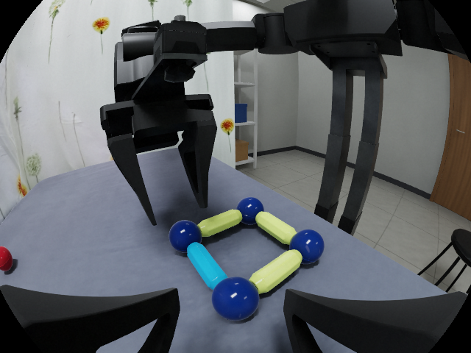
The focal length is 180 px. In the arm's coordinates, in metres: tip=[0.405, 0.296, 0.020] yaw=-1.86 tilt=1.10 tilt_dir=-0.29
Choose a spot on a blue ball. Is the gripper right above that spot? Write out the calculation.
Blue ball: pixel (228, 301)
Going straight down, the gripper lands at: (233, 333)
Gap right in the image ≈ -0.003 m
Gap up in the image ≈ 0.013 m
Image right, in the arm's axes = (cos(yaw), sin(yaw)) = (cos(-1.86), sin(-1.86)) = (-0.285, -0.958)
Image up, in the arm's axes = (-sin(yaw), cos(yaw)) = (0.958, -0.285)
Move = gap right × image right + gap up × image up = -0.003 × (-0.285, -0.958) + 0.013 × (0.958, -0.285) = (0.013, -0.001) m
Goal = tip + move = (0.405, 0.296) + (0.013, -0.001) = (0.418, 0.295) m
Length of the move = √(0.013² + (-0.001)²) = 0.013 m
Lined up (within 0.02 m)? 0.013 < 0.02, so yes
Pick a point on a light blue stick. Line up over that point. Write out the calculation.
Light blue stick: pixel (198, 258)
Going straight down, the gripper lands at: (233, 333)
Gap right in the image ≈ -0.030 m
Gap up in the image ≈ 0.060 m
Image right, in the arm's axes = (cos(yaw), sin(yaw)) = (cos(-1.86), sin(-1.86)) = (-0.285, -0.958)
Image up, in the arm's axes = (-sin(yaw), cos(yaw)) = (0.958, -0.285)
Move = gap right × image right + gap up × image up = -0.030 × (-0.285, -0.958) + 0.060 × (0.958, -0.285) = (0.066, 0.012) m
Goal = tip + move = (0.405, 0.296) + (0.066, 0.012) = (0.471, 0.308) m
Length of the move = √(0.066² + 0.012²) = 0.067 m
Lined up to begin with (within 0.02 m)? 0.067 ≥ 0.02, so no
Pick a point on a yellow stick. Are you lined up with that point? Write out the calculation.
Yellow stick: pixel (227, 220)
Going straight down, the gripper lands at: (233, 333)
Gap right in the image ≈ -0.007 m
Gap up in the image ≈ 0.114 m
Image right, in the arm's axes = (cos(yaw), sin(yaw)) = (cos(-1.86), sin(-1.86)) = (-0.285, -0.958)
Image up, in the arm's axes = (-sin(yaw), cos(yaw)) = (0.958, -0.285)
Move = gap right × image right + gap up × image up = -0.007 × (-0.285, -0.958) + 0.114 × (0.958, -0.285) = (0.111, -0.026) m
Goal = tip + move = (0.405, 0.296) + (0.111, -0.026) = (0.516, 0.270) m
Length of the move = √(0.111² + (-0.026)²) = 0.114 m
Lined up (within 0.02 m)? 0.114 ≥ 0.02, so no
